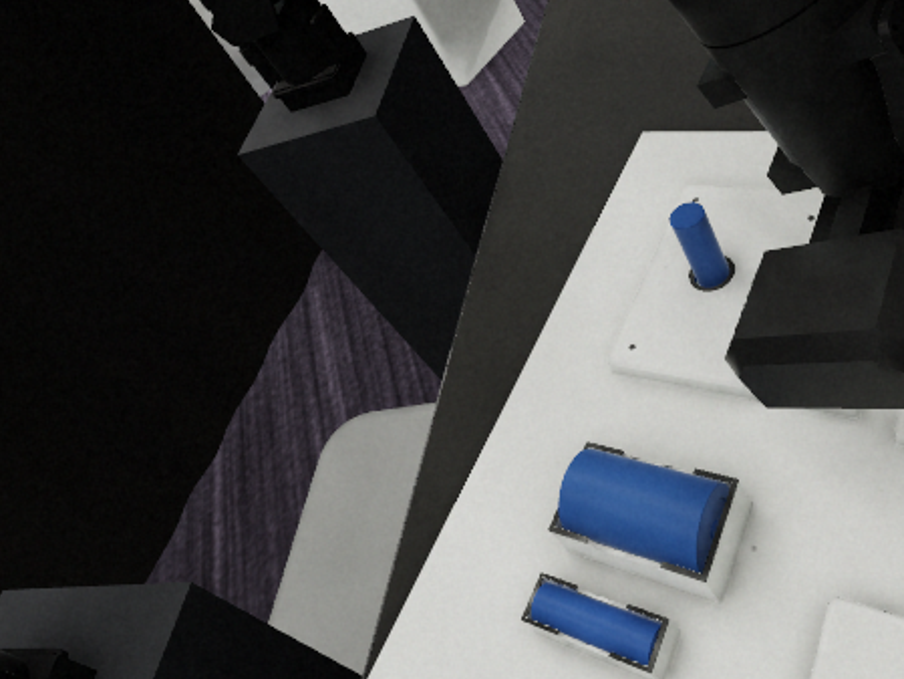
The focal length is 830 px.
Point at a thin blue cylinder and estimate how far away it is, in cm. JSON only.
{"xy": [556, 607], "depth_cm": 30.3}
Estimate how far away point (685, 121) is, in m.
0.492
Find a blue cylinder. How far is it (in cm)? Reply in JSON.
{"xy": [705, 244], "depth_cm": 36.3}
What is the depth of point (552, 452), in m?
0.367
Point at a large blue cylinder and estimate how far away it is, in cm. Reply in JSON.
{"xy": [677, 500], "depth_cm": 29.2}
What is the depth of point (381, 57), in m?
0.716
